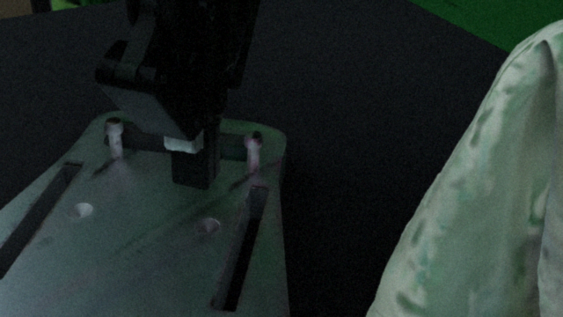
**Question:** How far is the point at (326,222) from me, looking through this camera, in cm?
**Answer:** 40 centimeters

**Question:** Figure out whether the point at (135,91) or the point at (148,204) is nearer the camera.
**Answer:** the point at (135,91)

**Question:** How far does the point at (427,305) lie from the point of view of this shot, in cm?
**Answer:** 19 centimeters

**Question:** Between the point at (325,171) and the point at (185,109), which is further from where the shot was taken?
**Answer:** the point at (325,171)

**Question:** Need depth of the point at (215,97) from the camera. Measure in cm.
**Answer:** 34 centimeters

**Question:** Estimate, in the real 3D scene, the distance from the point at (148,204) to the point at (326,222). Measure in cm.
**Answer:** 10 centimeters

